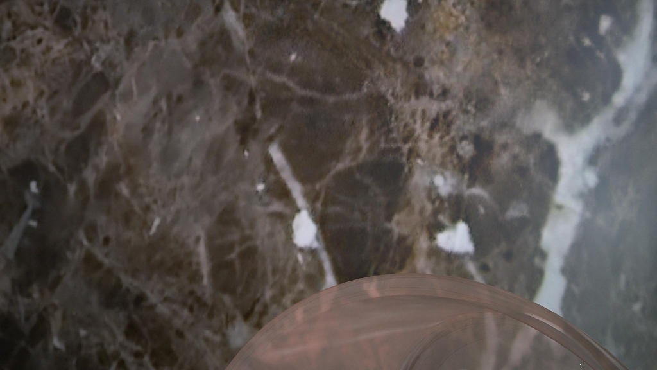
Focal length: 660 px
The depth of the spot at (327, 71) is 6.9 inches.
The distance between the camera and the spot at (641, 284) comes out to 6.8 inches.
In camera coordinates, the spot at (656, 187) has a depth of 6.9 inches.
